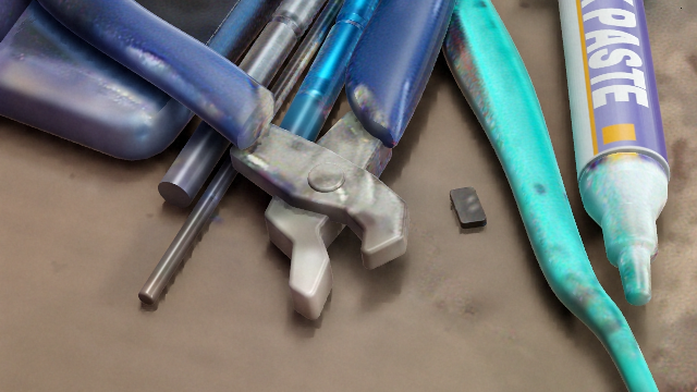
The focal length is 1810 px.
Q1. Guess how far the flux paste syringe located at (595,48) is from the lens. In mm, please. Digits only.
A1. 376

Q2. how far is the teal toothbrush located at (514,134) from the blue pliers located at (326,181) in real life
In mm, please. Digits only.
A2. 40

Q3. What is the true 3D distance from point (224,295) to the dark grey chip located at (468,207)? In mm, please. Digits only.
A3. 53

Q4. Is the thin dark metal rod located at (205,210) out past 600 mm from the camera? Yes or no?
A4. No.

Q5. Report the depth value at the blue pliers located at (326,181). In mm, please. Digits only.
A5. 368

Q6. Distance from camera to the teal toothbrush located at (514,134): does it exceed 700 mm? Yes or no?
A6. No.

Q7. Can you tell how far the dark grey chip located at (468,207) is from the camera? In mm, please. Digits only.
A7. 373

